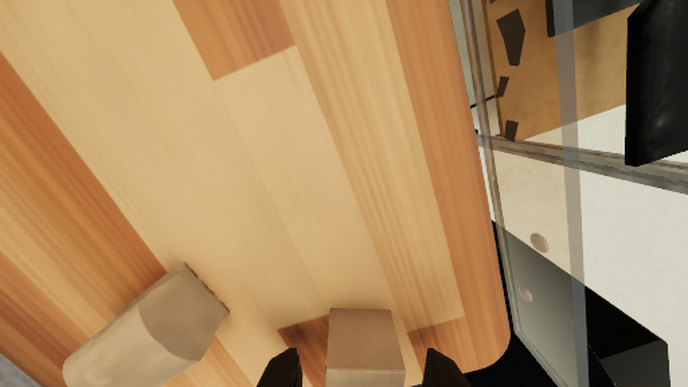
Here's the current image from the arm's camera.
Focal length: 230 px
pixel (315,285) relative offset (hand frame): 2.0 centimeters to the left, 2.9 centimeters up and 1.6 centimeters forward
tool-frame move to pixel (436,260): 3.3 centimeters to the right, 4.3 centimeters up and 1.6 centimeters forward
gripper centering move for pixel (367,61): 0.1 centimeters to the right and 11.9 centimeters up
